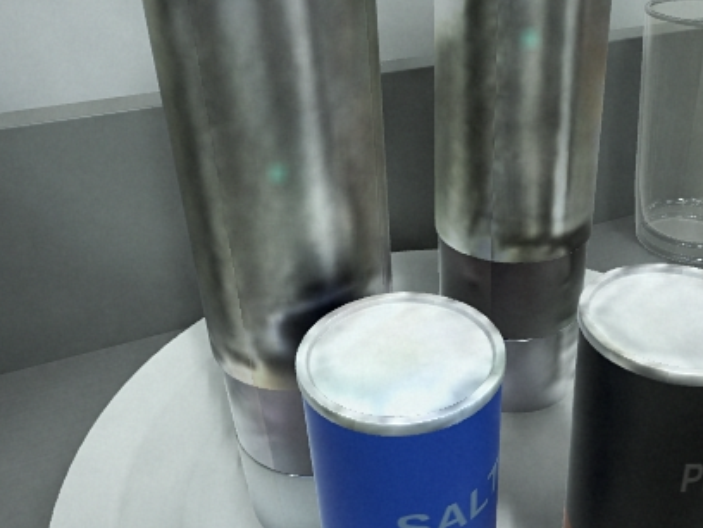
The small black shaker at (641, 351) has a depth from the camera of 0.13 m.
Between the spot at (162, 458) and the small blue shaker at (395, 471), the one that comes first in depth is the small blue shaker at (395, 471).
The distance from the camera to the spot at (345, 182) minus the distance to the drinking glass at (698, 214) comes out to -0.15 m.
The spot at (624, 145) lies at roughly 0.34 m from the camera.
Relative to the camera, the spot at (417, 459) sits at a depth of 0.13 m.
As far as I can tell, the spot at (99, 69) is 0.27 m from the camera.
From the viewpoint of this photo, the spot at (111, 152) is 0.26 m away.
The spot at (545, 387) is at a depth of 0.24 m.
